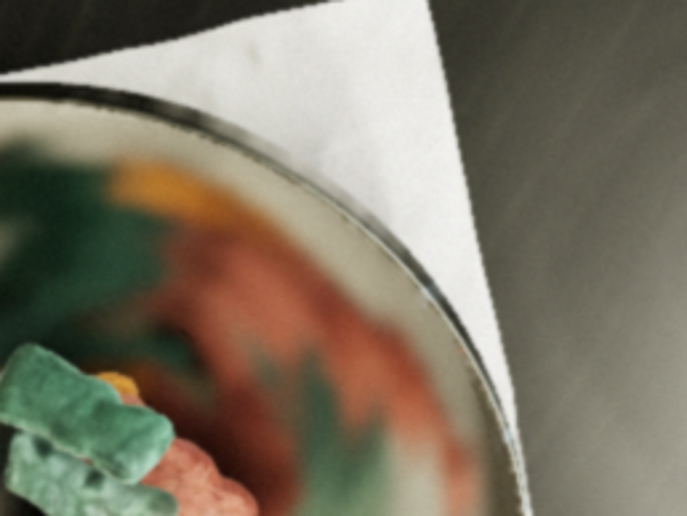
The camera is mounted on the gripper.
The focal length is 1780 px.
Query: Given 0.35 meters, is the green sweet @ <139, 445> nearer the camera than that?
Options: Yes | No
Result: Yes
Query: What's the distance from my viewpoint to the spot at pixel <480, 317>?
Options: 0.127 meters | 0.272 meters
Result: 0.272 meters
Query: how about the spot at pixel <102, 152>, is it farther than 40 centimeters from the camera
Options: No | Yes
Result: No
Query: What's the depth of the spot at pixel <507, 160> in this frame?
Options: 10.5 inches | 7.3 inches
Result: 10.5 inches
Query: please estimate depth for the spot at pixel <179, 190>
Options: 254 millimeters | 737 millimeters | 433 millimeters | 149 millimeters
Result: 254 millimeters
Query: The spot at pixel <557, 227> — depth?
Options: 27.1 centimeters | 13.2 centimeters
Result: 27.1 centimeters
